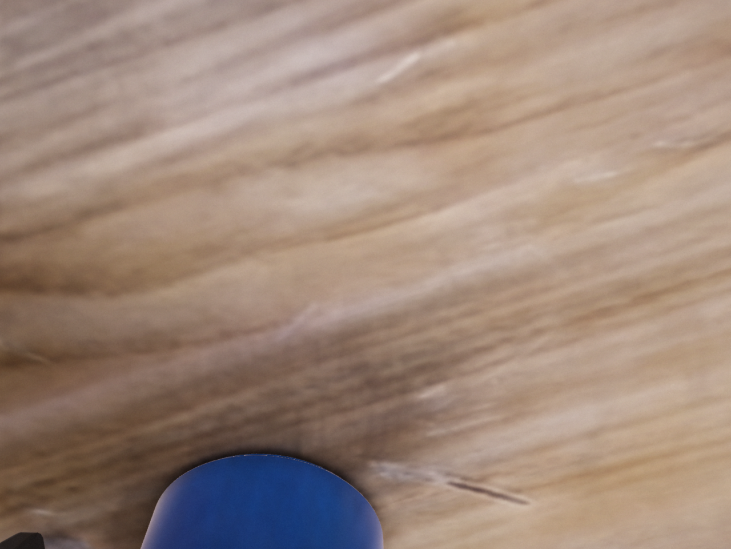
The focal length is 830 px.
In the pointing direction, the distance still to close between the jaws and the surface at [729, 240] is 6.8 centimeters.
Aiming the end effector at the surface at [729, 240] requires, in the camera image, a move up.
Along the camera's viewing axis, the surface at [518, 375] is 18.4 centimeters out.
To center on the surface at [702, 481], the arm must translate right.
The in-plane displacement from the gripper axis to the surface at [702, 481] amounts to 7.7 centimeters right and 4.3 centimeters down.
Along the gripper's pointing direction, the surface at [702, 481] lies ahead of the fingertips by 8.1 centimeters.
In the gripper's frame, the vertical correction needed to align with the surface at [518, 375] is 1.2 centimeters down.
